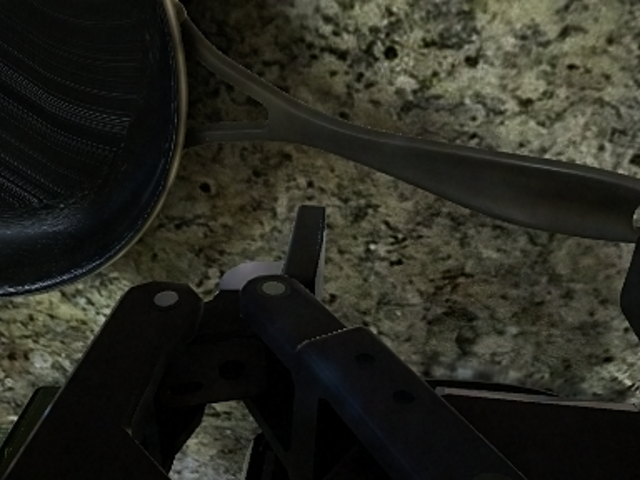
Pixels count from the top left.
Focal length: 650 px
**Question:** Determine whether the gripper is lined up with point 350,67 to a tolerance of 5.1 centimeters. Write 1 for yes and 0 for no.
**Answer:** 1

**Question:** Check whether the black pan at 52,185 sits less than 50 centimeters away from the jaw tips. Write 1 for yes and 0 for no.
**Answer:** 1

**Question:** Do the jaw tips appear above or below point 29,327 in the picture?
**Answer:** above

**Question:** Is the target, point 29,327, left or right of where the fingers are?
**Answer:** left

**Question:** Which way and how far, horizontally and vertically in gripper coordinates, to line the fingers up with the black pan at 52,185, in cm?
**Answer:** left: 19.7 and down: 6.0

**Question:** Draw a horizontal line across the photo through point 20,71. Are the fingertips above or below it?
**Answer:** below

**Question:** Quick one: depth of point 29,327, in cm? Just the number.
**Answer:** 41.5

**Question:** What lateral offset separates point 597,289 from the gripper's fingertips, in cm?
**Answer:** right: 10.1

